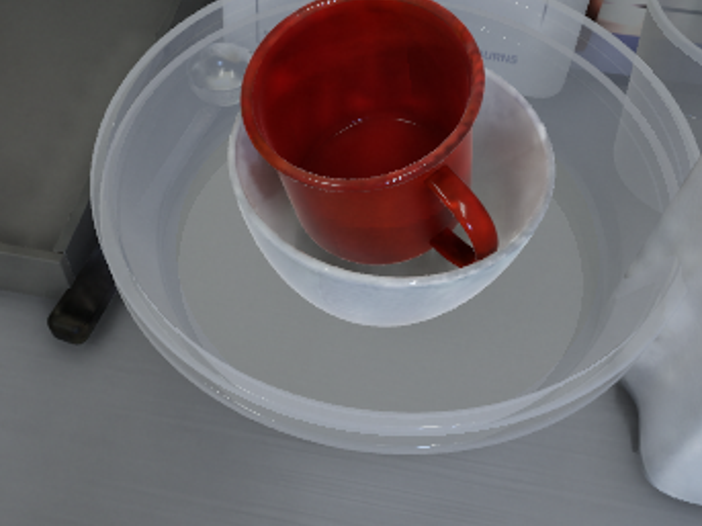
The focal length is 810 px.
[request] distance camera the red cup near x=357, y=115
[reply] 38.2 cm
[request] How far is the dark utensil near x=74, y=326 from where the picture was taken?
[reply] 36.9 cm
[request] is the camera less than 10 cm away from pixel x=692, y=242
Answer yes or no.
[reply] no
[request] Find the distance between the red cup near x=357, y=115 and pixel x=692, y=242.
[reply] 15.6 cm
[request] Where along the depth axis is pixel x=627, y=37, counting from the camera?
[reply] 46.8 cm
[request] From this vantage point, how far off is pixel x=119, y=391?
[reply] 36.8 cm
